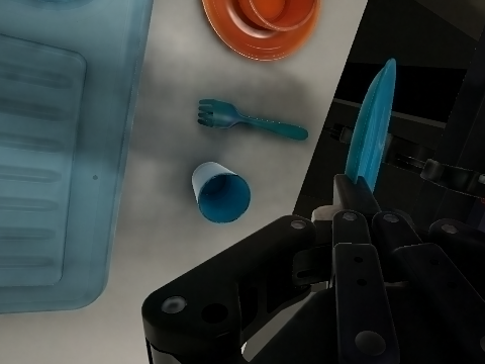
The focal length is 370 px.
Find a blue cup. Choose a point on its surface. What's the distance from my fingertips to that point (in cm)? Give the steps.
Where the fingertips would meet: pixel (346, 193), depth: about 17.2 cm
Blue cup: pixel (220, 199), depth: about 32.5 cm
Ahead = object depth - fingertip depth = 32.5 - 17.2 = 15.3 cm
Right of the fingertips: about -8.8 cm
Down from the fingertips: about 1.0 cm
Straight-line distance = sqrt(ahead^2 + right^2 + down^2) = sqrt(15.3^2 + (-8.8)^2 + 1.0^2) = 17.7 cm
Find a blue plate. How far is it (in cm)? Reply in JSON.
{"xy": [376, 126], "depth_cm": 23.2}
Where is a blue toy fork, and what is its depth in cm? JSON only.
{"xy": [219, 117], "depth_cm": 31.2}
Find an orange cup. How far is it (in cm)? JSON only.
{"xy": [304, 8], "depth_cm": 29.0}
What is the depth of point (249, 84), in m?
0.322
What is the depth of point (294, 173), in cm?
36.8
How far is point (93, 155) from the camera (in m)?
0.196
